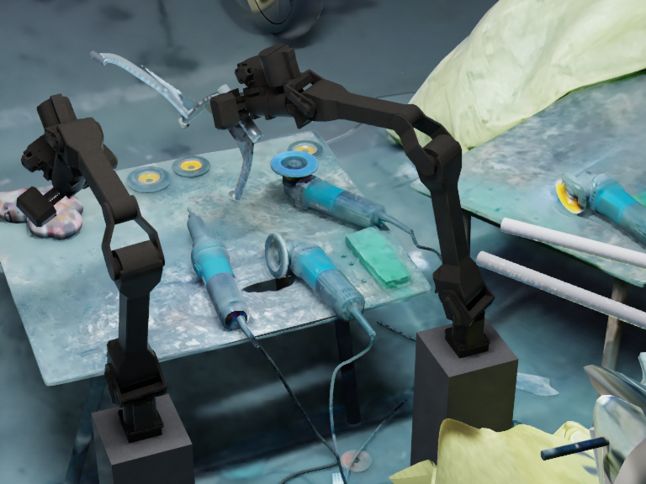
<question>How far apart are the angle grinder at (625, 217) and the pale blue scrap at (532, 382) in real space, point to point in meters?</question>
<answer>0.48</answer>
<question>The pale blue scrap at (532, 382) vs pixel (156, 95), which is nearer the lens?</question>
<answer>pale blue scrap at (532, 382)</answer>
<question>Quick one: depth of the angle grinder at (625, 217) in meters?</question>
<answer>2.81</answer>
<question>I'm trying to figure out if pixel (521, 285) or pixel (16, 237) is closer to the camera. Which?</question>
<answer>pixel (16, 237)</answer>
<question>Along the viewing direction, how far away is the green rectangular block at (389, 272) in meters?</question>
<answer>2.81</answer>
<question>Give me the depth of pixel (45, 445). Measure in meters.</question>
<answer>3.01</answer>
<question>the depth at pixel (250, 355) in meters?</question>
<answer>3.22</answer>
